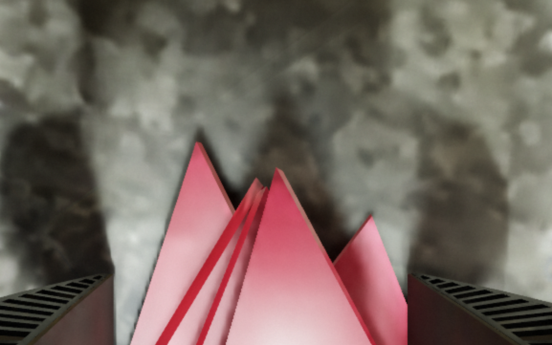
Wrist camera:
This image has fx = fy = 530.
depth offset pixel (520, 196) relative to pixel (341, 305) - 1.3 in.
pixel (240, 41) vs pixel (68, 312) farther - Pixel (240, 41).
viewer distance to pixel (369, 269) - 6.0 in.
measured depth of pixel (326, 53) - 5.8 in.
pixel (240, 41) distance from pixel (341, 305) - 2.9 in.
